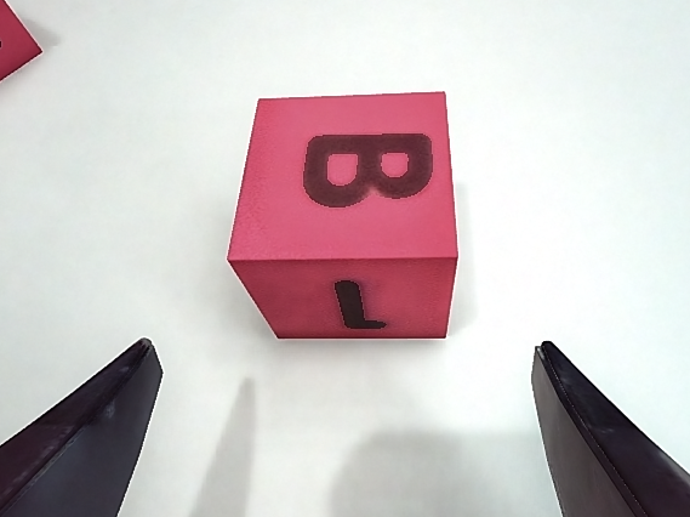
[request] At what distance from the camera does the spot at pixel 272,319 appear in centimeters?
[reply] 14.4 cm.
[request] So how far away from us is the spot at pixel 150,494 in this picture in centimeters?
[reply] 14.2 cm.
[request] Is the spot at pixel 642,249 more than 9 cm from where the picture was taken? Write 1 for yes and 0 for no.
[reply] 1
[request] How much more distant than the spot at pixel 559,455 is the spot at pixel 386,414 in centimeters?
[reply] 5.3 cm.
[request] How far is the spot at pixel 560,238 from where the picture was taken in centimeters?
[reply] 16.3 cm.
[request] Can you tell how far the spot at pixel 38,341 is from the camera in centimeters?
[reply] 16.7 cm.
